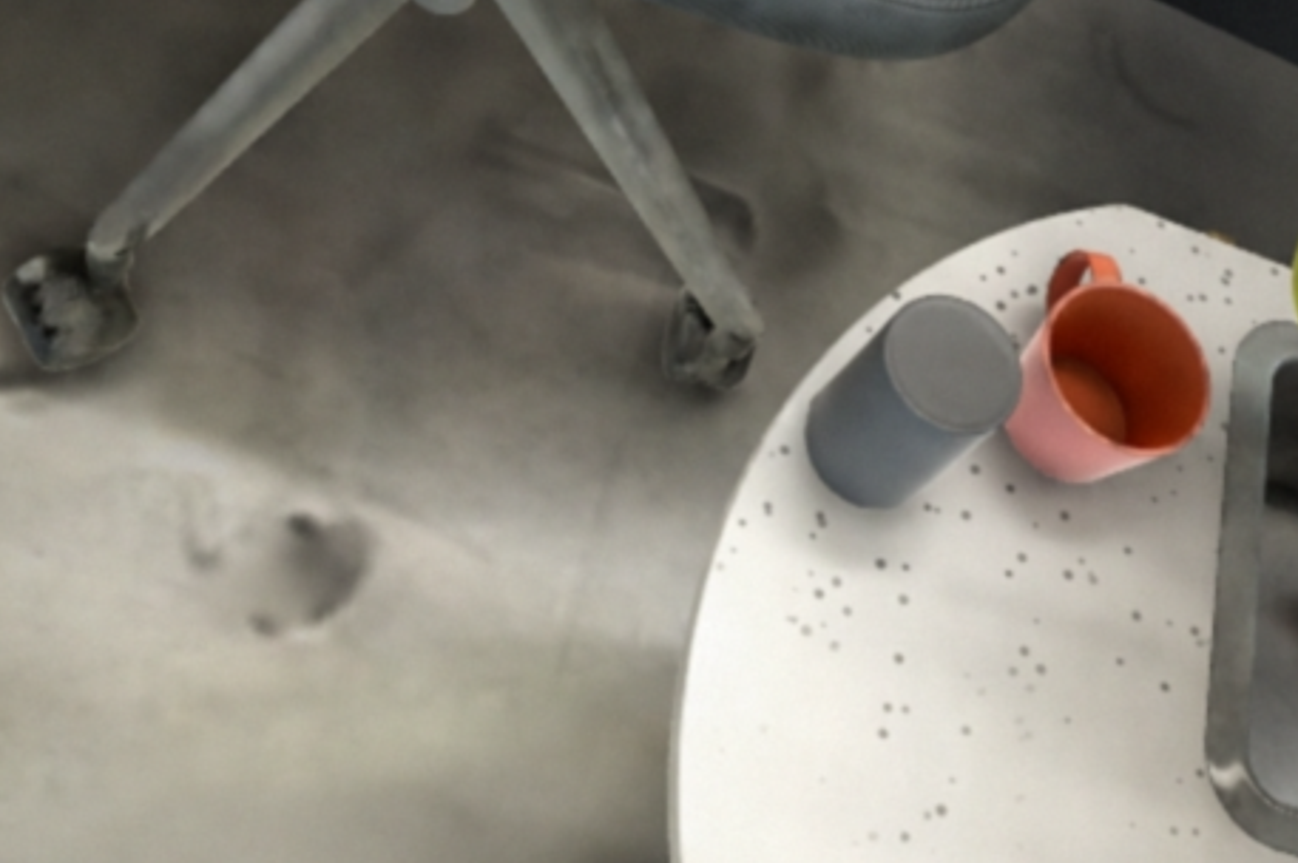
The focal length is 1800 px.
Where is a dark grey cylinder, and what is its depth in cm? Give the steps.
Pixel: (947, 401)
Endpoints: (859, 352), (963, 456)
Apparent size = √((963 − 859)² + (456 − 352)²) = 147 px
Physical size ≈ 4.1 cm
Depth = focal length × physical size ÷ apparent size = 1800 × 4.1 ÷ 147 = 50.2 cm
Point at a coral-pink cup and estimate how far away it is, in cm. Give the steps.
Pixel: (1123, 401)
Endpoints: (1079, 482), (1148, 292)
Apparent size = √((1148 − 1079)² + (482 − 292)²) = 202 px
Physical size ≈ 6.3 cm
Depth = focal length × physical size ÷ apparent size = 1800 × 6.3 ÷ 202 = 56.1 cm
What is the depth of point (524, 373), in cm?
114.4
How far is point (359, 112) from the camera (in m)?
1.178
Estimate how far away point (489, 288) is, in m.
1.160
